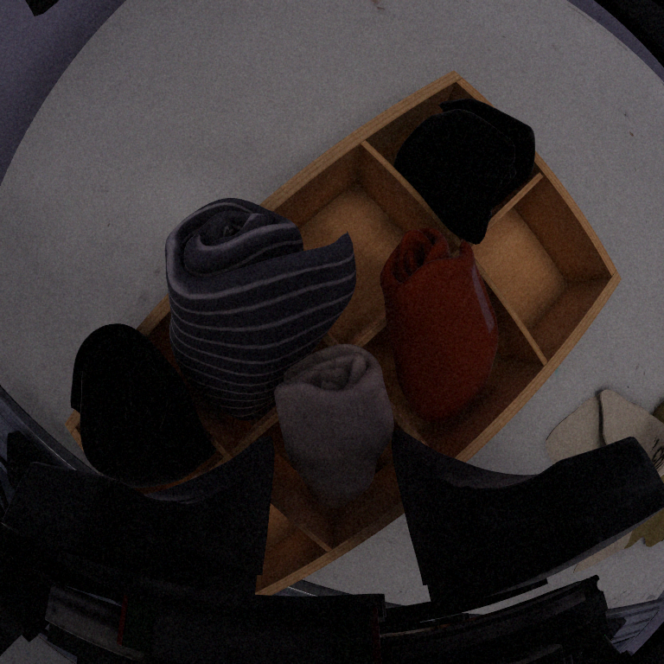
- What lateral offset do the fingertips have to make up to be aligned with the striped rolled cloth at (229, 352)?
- left 3.7cm
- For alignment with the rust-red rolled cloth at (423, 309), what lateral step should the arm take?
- right 3.2cm
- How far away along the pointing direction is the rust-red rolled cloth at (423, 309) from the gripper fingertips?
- 0.5cm
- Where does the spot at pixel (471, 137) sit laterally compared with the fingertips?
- right 6.3cm
